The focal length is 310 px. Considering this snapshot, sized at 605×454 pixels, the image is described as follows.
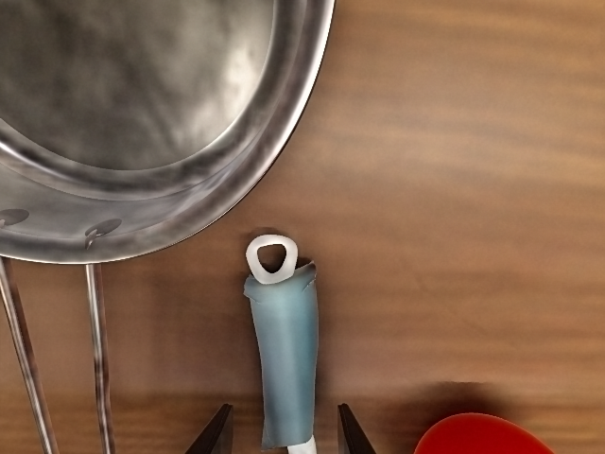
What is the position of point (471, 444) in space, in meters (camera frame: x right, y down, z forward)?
(0.046, 0.059, 0.085)

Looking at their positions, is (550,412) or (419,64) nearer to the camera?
(419,64)

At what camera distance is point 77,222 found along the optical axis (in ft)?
0.21

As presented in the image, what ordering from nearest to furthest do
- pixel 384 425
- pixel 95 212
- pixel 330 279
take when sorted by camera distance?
pixel 95 212
pixel 330 279
pixel 384 425

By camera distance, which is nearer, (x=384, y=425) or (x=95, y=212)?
(x=95, y=212)

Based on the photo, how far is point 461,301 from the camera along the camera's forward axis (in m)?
0.09

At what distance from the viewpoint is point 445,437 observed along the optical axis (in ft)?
0.30

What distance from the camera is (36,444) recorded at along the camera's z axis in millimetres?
111

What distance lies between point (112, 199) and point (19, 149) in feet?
0.08

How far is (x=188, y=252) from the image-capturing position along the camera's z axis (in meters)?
0.09

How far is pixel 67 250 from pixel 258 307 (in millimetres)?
42

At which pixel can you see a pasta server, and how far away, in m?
(286, 364), 0.086 m

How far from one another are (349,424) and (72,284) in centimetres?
8.5

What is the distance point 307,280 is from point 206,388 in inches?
2.25

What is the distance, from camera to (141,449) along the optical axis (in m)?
0.11

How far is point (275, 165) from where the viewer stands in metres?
0.08

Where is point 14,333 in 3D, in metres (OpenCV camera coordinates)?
(-0.058, 0.022, 0.063)

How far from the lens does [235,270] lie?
0.287ft
